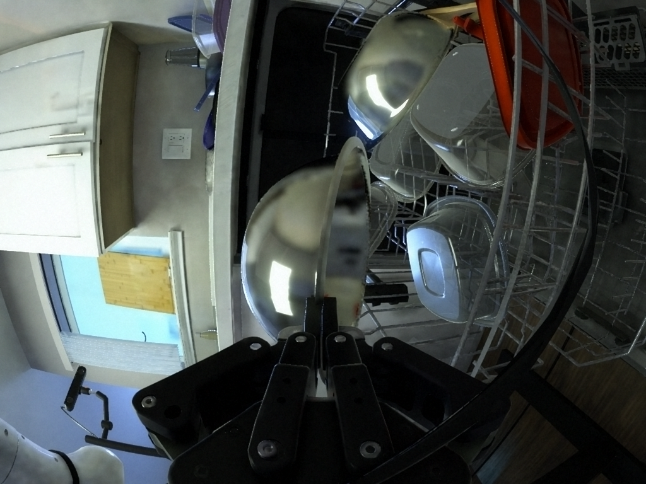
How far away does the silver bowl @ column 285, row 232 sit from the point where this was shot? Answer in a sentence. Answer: The silver bowl @ column 285, row 232 sits about 175 mm away.
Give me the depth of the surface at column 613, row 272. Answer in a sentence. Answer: That's 410 mm.
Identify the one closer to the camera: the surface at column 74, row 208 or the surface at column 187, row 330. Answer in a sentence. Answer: The surface at column 74, row 208 is nearer the lens.
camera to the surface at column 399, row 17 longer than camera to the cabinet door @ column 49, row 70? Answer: No.
